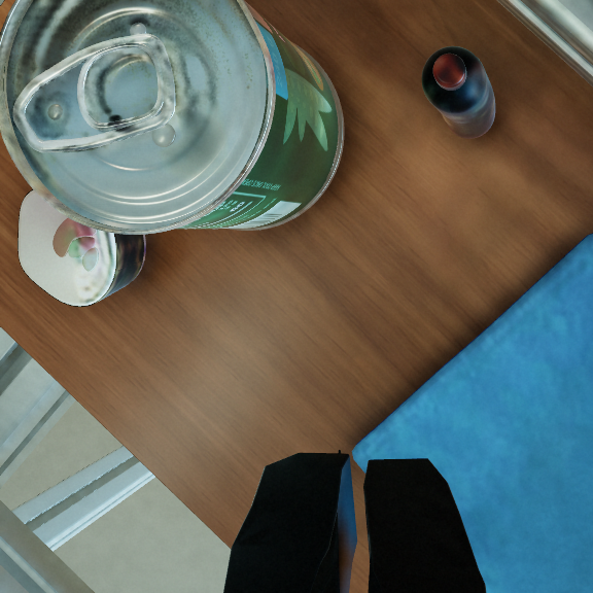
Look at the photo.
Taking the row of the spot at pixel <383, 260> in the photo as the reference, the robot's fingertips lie below it.
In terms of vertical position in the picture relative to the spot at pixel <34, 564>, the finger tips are further up.
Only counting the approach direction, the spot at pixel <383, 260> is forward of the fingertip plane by 11.6 cm.
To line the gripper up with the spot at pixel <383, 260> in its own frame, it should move 0.3 cm right and 1.2 cm down.
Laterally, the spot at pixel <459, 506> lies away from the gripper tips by 2.8 cm right.
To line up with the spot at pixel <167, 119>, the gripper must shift left.
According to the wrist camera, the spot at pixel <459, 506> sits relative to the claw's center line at 8.2 cm down.
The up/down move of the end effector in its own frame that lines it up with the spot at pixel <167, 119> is 5.2 cm up.
